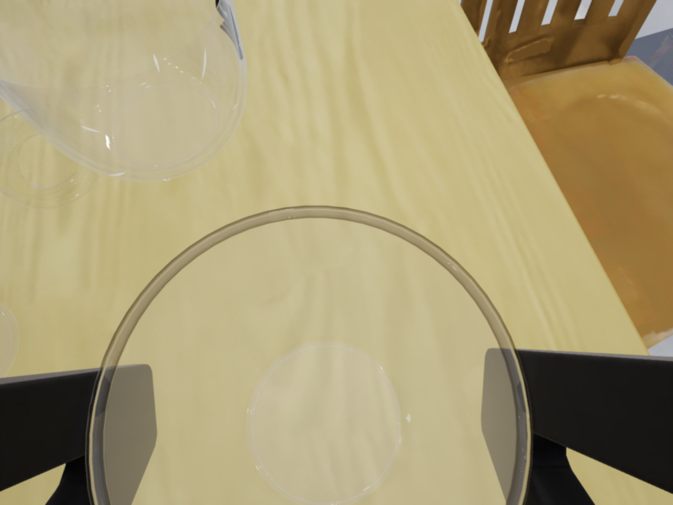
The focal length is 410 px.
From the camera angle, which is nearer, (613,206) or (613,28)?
(613,206)

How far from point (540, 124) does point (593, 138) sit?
0.078 meters

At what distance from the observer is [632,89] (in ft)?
2.177

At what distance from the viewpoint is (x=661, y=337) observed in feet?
1.644

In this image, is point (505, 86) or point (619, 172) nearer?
point (619, 172)

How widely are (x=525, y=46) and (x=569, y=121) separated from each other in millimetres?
134

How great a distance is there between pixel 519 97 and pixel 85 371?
734 mm

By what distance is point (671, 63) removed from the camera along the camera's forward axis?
1.247m

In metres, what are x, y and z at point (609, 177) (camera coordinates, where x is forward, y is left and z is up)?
(0.595, -0.391, 0.107)

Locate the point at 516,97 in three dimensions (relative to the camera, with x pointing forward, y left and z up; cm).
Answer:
(65.9, -28.5, 24.6)

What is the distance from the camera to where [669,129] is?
629 mm

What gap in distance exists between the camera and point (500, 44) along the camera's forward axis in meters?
0.619

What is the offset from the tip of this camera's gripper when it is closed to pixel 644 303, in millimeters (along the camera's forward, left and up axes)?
(449, -388, -40)

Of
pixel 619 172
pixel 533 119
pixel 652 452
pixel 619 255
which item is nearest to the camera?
pixel 652 452

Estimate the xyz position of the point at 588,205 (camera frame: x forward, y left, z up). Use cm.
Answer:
(57.6, -35.0, 6.5)

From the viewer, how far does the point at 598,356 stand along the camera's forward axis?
0.039 meters

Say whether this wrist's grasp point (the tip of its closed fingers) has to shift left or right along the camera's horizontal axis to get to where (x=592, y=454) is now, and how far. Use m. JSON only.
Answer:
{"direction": "right", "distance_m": 0.028}

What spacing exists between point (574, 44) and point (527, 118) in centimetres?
14.9

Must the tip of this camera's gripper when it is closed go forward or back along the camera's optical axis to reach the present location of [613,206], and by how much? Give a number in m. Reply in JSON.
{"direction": "forward", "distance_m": 0.506}

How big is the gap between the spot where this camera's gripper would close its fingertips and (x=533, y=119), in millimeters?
688

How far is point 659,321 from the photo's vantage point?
509mm

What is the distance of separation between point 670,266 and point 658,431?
0.650 m

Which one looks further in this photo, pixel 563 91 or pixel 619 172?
pixel 563 91

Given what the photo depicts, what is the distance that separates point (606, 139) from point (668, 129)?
0.327 feet

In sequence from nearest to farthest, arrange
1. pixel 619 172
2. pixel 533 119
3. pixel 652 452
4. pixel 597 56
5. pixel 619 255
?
pixel 652 452, pixel 619 255, pixel 619 172, pixel 533 119, pixel 597 56

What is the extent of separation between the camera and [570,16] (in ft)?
2.040

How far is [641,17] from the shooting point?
0.622 m
